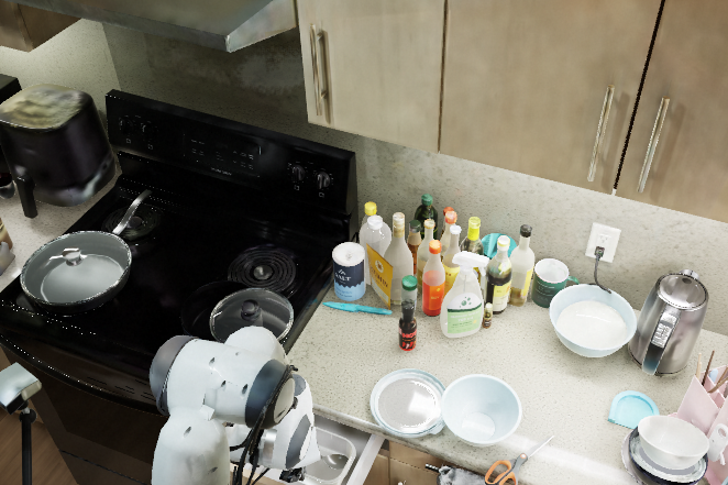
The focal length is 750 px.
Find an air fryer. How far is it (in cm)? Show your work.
Location: (39, 132)
Edges: (34, 84), (76, 205)
Span in the image = sqrt((76 - 34)^2 + (205 - 84)^2) = 128 px
True span: about 37.8 cm
Distance = focal length * true span / span in the image = 750 * 37.8 / 128 = 221.5 cm
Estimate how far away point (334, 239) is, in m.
2.118
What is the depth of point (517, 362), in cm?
191.3
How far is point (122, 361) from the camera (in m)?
1.813
